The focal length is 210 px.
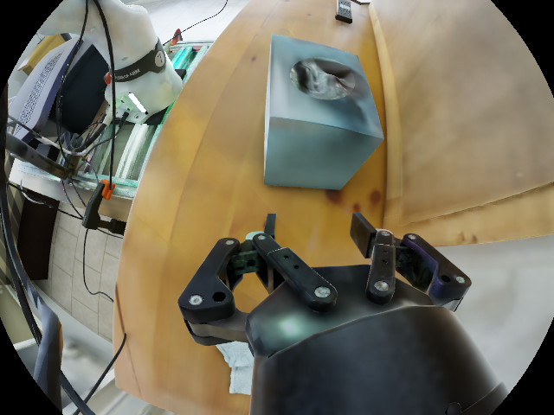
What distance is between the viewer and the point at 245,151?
296mm

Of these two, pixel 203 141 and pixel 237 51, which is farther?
pixel 237 51

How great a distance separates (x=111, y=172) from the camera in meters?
0.297

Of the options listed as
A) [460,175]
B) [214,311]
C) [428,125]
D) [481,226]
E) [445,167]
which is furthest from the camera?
[428,125]

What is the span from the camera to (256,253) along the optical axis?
11.6cm

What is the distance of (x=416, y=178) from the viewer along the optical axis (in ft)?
0.742

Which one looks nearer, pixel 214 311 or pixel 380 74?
pixel 214 311

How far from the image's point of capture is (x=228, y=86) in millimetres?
318

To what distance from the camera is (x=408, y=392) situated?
0.019m

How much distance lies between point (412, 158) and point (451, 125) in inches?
3.24

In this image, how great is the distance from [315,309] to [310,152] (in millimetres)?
171

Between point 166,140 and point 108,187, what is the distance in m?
0.190

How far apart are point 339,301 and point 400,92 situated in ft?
1.246

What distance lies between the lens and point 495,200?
0.102m

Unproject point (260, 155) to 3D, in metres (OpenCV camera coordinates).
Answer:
(-0.024, -0.078, 0.297)

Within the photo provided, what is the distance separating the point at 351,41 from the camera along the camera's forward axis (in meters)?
0.391

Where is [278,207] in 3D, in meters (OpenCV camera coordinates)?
(0.002, -0.001, 0.285)
